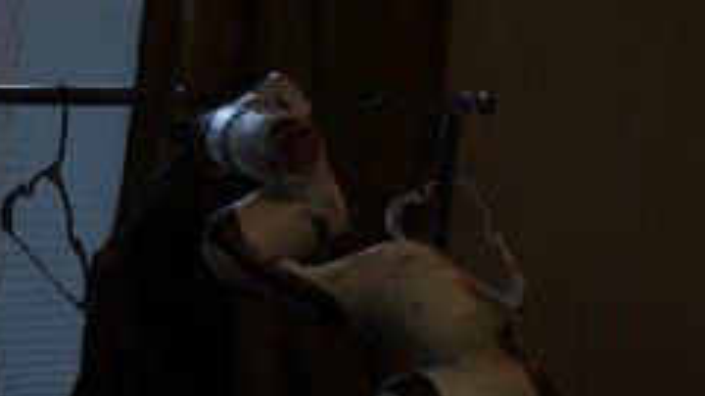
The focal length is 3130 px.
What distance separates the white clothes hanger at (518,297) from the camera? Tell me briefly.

395 centimetres.

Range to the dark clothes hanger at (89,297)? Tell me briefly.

Estimated at 370 centimetres.

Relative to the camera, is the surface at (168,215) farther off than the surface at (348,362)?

nope

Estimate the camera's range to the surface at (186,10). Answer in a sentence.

It's 466 centimetres away.

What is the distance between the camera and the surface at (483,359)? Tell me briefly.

Somewhere near 341 centimetres.

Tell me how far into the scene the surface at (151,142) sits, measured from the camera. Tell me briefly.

About 477 centimetres from the camera.

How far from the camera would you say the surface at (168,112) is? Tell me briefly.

Roughly 474 centimetres from the viewpoint.

